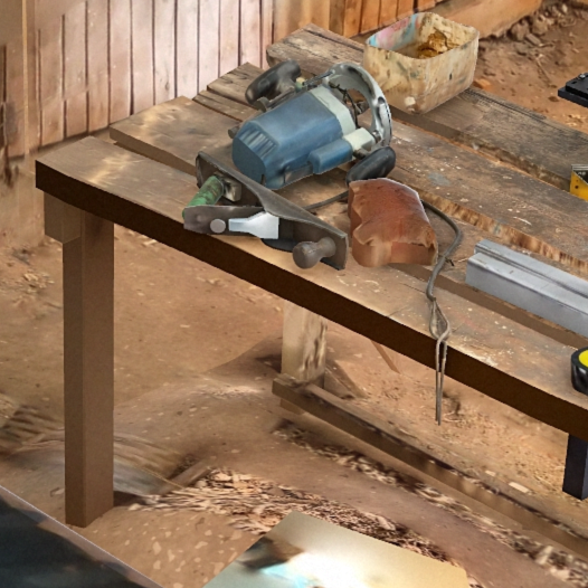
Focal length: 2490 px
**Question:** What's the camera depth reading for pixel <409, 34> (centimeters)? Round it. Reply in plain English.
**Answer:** Approximately 408 cm.

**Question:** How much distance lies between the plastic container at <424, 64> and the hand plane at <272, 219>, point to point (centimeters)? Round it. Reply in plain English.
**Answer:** Looks like 49 cm.

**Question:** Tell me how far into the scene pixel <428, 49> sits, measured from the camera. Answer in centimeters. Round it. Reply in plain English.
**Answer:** The depth is 412 cm.

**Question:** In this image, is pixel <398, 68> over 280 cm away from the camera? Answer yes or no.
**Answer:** Yes

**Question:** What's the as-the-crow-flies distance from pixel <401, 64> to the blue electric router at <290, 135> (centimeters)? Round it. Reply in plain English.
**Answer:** Estimated: 31 cm.

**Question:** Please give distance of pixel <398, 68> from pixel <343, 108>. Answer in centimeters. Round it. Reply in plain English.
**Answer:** That's roughly 23 cm.

